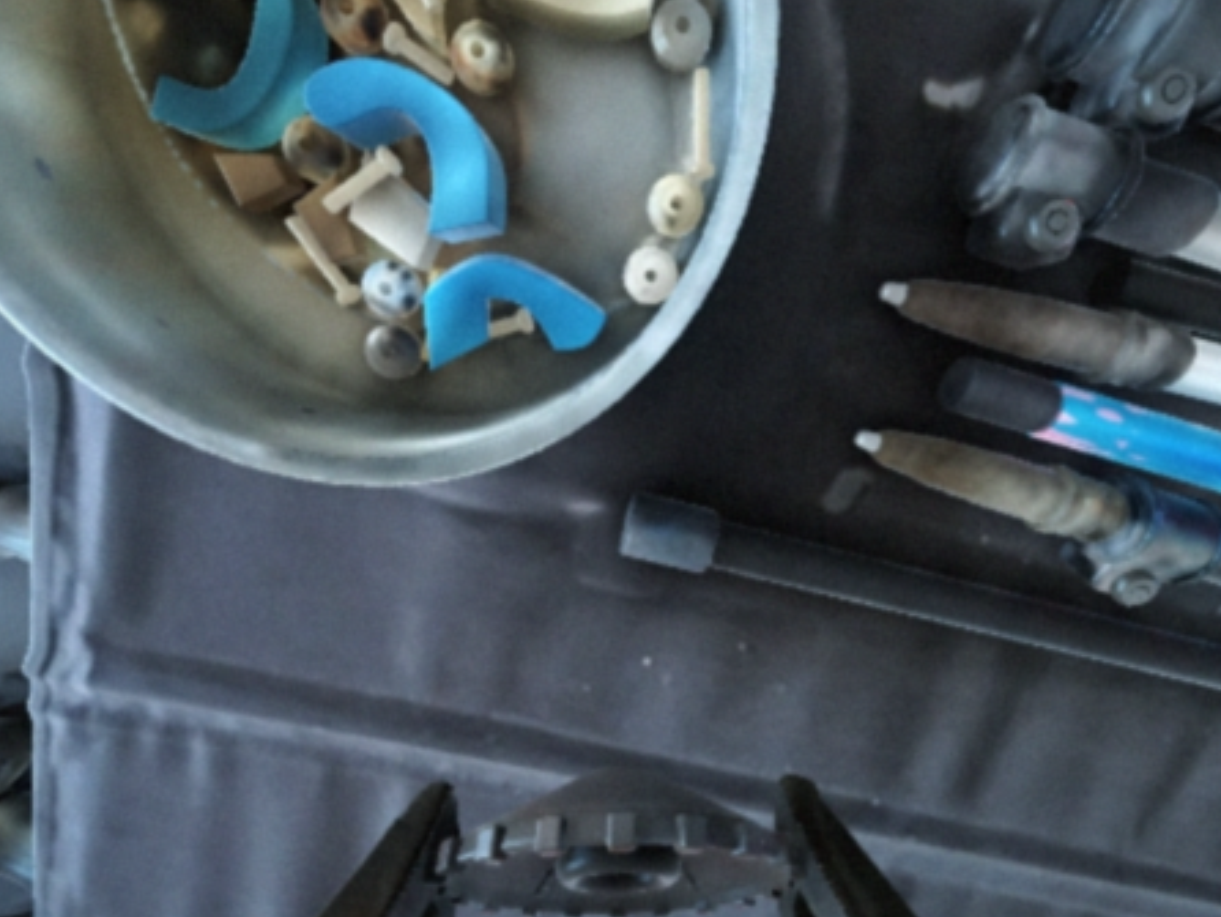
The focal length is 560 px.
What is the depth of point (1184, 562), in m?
0.143
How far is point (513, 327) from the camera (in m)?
0.138
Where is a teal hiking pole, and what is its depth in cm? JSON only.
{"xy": [1142, 20], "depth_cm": 11.3}
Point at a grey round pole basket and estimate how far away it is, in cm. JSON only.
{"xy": [568, 863], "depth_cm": 7.8}
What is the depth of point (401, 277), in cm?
13.2
